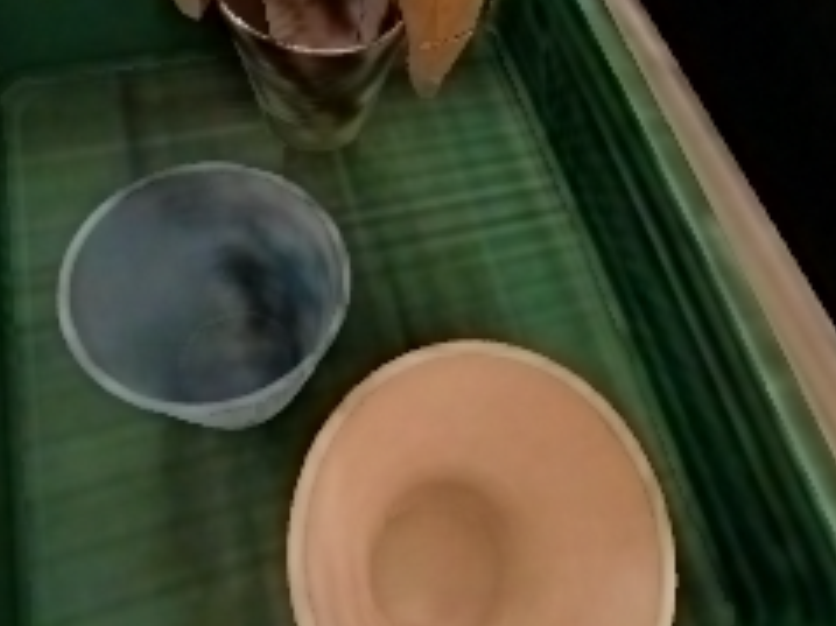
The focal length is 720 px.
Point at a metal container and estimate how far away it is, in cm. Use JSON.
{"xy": [295, 22], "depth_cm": 29.3}
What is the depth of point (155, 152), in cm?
31.4
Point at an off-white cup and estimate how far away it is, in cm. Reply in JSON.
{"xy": [428, 533], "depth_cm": 26.1}
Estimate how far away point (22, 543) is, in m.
0.237
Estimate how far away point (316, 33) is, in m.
0.301
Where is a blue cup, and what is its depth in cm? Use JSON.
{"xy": [218, 299], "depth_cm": 27.5}
